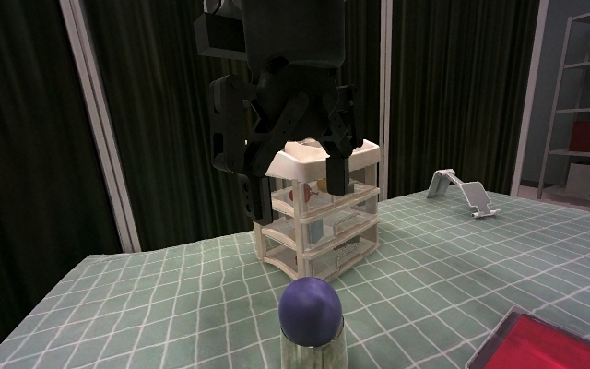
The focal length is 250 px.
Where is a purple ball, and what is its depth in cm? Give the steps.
Position in the image: (316, 326)
Endpoints: (278, 311), (342, 311)
Apparent size = 342 − 278 = 64 px
True size ≈ 5.8 cm
Depth = focal length × true size / apparent size = 250 × 5.8 / 64 = 22.7 cm
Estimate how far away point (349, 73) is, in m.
0.980
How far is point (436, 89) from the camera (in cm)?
104.3
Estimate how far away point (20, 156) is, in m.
0.532
